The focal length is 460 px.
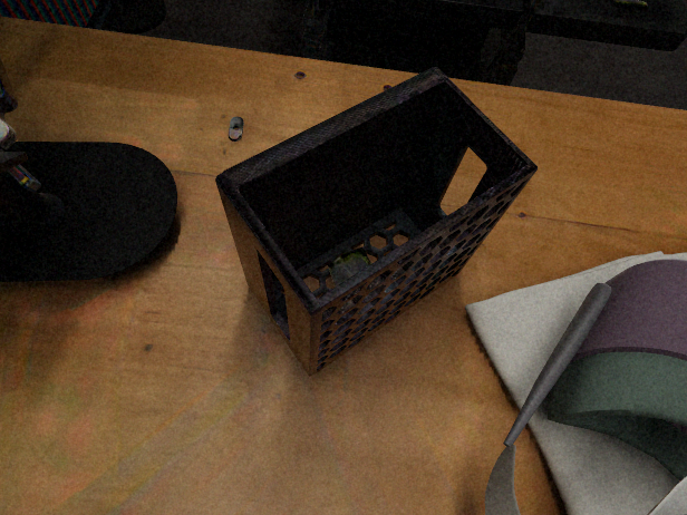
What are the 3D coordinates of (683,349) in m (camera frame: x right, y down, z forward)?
(0.168, 0.046, 0.227)

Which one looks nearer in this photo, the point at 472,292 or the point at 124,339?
the point at 124,339

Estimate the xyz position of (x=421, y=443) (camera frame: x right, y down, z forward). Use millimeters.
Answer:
(49, 118, 292)

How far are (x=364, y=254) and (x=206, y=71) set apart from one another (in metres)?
0.227

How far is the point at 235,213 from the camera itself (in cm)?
21.0

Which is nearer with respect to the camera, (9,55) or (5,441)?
(5,441)

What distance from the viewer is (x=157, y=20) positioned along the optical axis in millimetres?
1625

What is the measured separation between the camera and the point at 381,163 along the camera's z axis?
0.905 ft

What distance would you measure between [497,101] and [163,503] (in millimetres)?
407

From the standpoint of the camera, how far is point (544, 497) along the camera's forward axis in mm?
284

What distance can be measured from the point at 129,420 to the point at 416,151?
0.804ft

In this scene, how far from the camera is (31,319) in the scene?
12.13 inches

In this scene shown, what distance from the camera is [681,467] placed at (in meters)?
0.271

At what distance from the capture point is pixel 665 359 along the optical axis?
229 millimetres

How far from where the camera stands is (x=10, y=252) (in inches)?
11.90

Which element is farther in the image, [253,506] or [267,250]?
[253,506]

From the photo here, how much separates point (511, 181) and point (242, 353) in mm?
199
